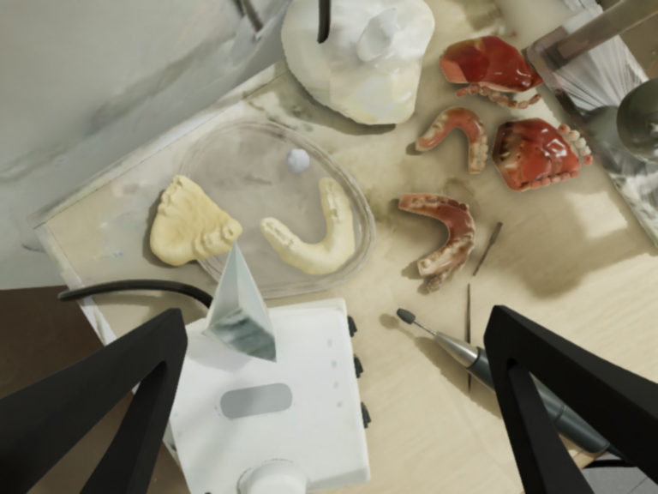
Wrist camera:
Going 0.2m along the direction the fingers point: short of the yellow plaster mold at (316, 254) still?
no
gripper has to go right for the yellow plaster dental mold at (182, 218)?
no
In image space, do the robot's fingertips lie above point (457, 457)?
yes
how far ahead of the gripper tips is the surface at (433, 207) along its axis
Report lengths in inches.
around 6.6in
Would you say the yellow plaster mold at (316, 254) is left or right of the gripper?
left
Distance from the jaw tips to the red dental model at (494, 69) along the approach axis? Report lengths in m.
around 0.213m
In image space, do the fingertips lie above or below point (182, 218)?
below
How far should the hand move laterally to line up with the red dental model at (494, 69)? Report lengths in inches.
right: 4.5in
